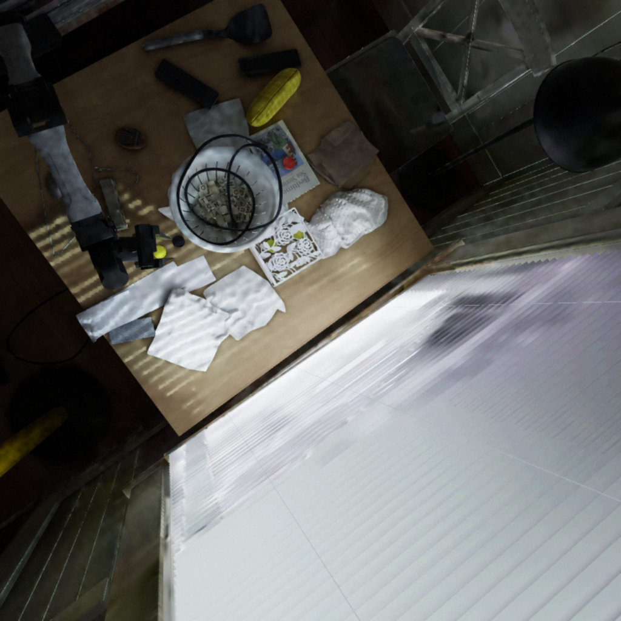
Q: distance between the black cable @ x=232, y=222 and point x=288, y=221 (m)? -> Looks like 0.15 m.
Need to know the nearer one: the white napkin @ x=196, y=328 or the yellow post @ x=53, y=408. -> The white napkin is closest.
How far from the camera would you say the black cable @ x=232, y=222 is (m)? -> Estimated at 1.37 m.
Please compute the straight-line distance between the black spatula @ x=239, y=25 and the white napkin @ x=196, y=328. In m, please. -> 0.82 m or so.
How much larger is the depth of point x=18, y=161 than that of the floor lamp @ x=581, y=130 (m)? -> Roughly 0.25 m.
